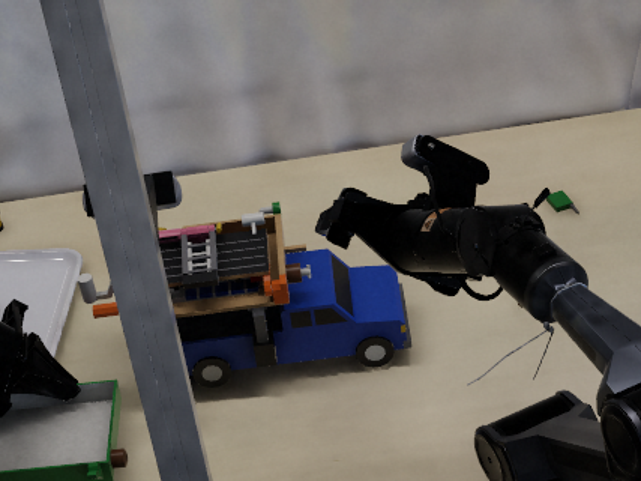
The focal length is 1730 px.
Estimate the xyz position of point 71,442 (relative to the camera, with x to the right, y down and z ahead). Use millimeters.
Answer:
(-263, 213, 1835)

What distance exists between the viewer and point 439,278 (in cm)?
162.9

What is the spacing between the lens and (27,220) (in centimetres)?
220.5

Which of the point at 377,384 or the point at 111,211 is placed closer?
the point at 111,211

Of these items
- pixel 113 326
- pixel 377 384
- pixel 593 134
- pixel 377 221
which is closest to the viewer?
pixel 377 221

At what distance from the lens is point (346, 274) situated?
1933 mm

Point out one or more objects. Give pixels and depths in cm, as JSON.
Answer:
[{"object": "latch", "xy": [83, 278], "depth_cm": 184.0}, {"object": "rectangular panel", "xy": [239, 260], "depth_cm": 185.1}]

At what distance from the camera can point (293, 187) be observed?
7.216 ft

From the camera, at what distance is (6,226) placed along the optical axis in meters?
2.200

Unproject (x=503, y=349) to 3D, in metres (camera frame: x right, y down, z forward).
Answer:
(0.202, 0.120, 1.913)

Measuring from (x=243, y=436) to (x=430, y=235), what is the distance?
1.405 ft

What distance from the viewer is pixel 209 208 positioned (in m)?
2.183

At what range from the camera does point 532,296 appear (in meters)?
1.387

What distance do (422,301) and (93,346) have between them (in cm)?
38.1

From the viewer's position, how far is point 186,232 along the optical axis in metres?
1.875

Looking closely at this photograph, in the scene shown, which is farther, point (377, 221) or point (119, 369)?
point (119, 369)

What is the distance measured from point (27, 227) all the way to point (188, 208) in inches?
8.04

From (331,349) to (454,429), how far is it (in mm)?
169
